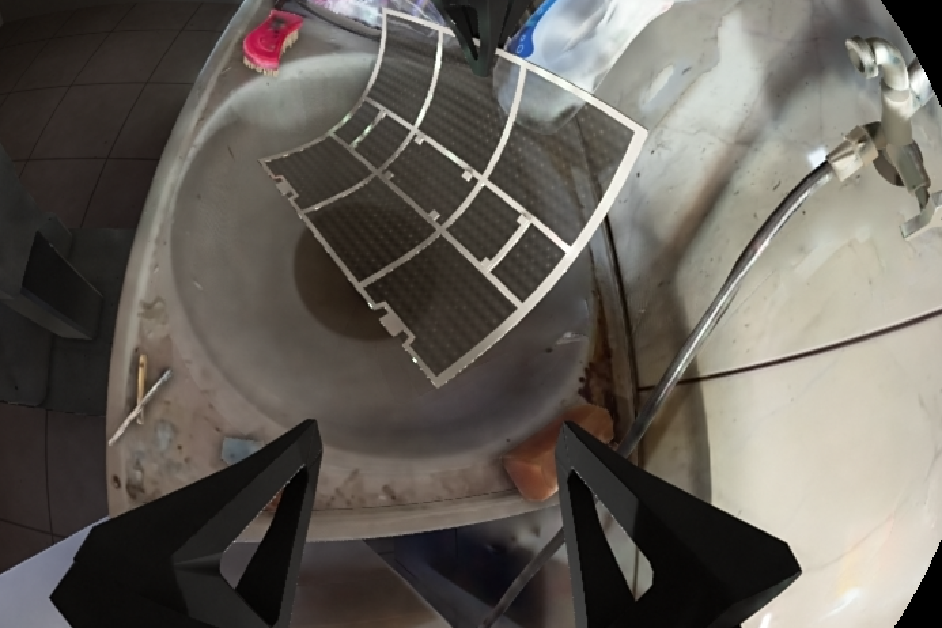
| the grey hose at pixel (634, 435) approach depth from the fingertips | 13.7 centimetres |
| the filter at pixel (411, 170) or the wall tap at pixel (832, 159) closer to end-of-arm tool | the filter |
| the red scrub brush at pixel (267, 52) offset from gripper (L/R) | left by 18.3 centimetres |
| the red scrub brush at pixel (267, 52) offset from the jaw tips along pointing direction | 29.9 centimetres |
